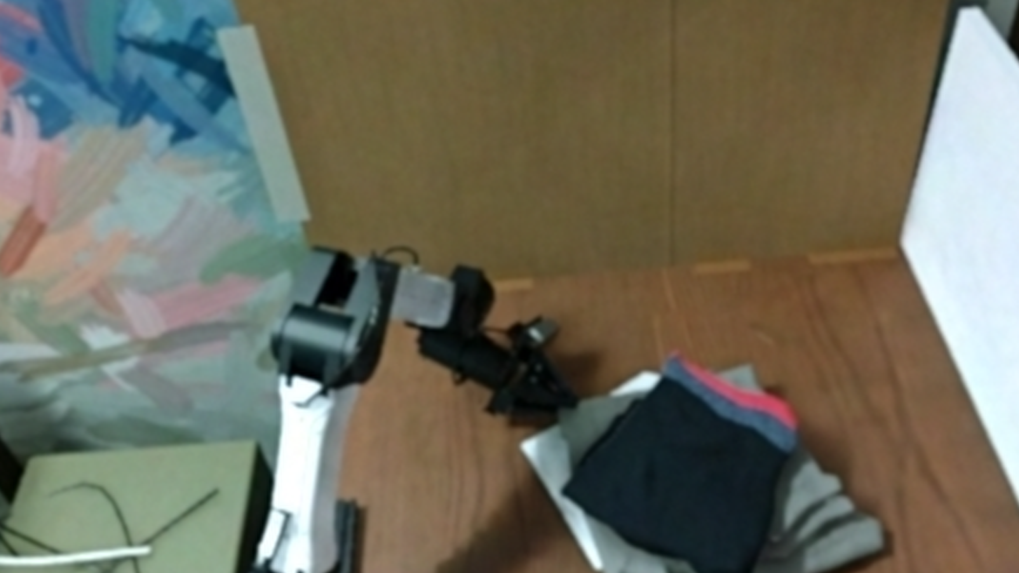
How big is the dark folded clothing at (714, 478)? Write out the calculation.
True span ≈ 20.1 cm
Endpoints: (608, 425), (774, 508)
Span in the image = √((774 − 608)² + (508 − 425)²) = 186 px
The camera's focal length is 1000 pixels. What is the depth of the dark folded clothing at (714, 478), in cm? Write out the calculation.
Depth = focal length × true span / span in the image = 1000 × 20.1 / 186 = 108.1 cm
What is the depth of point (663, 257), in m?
1.424
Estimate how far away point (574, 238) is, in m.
1.409
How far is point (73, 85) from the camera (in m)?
1.291
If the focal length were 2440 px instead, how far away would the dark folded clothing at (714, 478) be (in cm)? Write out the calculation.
Depth = focal length × true span / span in the image = 2440 × 20.1 / 186 = 263.7 cm
